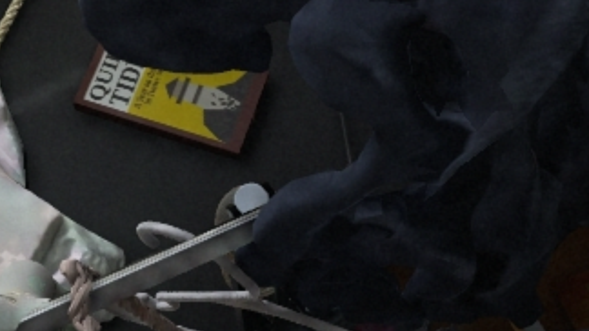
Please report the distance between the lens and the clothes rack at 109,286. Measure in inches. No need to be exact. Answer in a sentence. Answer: From the lens, the clothes rack at 109,286 is about 25 inches away.
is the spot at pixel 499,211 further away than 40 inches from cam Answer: no
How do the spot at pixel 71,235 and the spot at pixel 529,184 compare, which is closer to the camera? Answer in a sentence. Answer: Of the two, the spot at pixel 71,235 and the spot at pixel 529,184, the one nearest the camera is the spot at pixel 529,184.
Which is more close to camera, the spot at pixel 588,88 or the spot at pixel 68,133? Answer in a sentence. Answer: In this photo, of the spot at pixel 588,88 and the spot at pixel 68,133, the one closer to the camera is the spot at pixel 588,88.
